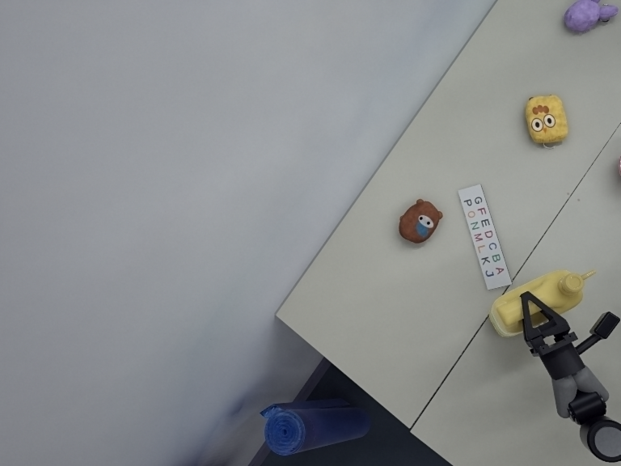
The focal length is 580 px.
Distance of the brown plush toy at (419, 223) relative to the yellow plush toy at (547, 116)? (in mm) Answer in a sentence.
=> Taking depth into account, the yellow plush toy at (547, 116) and the brown plush toy at (419, 223) are 358 mm apart.
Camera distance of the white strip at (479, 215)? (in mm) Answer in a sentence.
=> The camera's distance to the white strip at (479, 215) comes out to 1266 mm.
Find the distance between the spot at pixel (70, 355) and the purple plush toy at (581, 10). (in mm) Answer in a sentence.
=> The direct distance between the spot at pixel (70, 355) and the purple plush toy at (581, 10) works out to 1234 mm.
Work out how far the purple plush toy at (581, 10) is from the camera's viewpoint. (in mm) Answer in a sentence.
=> Judging by eye, the purple plush toy at (581, 10) is 1270 mm from the camera.
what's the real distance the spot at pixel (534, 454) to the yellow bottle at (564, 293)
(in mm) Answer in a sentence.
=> The direct distance between the spot at pixel (534, 454) and the yellow bottle at (564, 293) works out to 358 mm.
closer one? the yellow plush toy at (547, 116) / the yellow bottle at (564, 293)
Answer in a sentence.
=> Between the yellow plush toy at (547, 116) and the yellow bottle at (564, 293), the one closer to the camera is the yellow bottle.
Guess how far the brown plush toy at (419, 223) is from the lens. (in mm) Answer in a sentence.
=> The camera sees the brown plush toy at (419, 223) at a depth of 1253 mm.
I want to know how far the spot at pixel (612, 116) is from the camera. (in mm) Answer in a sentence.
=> Seen from the camera, the spot at pixel (612, 116) lies at a depth of 1243 mm.
